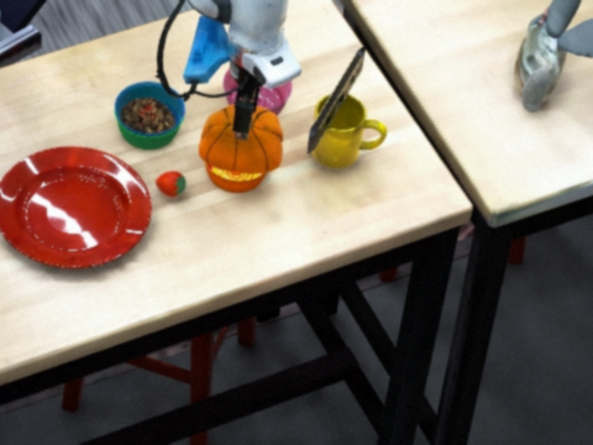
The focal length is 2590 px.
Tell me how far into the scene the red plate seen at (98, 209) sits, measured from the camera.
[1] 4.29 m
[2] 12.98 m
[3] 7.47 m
1

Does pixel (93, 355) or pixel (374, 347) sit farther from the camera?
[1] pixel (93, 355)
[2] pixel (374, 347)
2

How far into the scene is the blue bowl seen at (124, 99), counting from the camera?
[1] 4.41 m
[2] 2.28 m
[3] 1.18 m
1

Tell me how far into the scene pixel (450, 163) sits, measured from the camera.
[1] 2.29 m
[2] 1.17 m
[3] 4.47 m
3

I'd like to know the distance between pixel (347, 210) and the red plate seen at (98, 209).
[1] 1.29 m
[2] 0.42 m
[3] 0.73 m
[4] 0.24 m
2

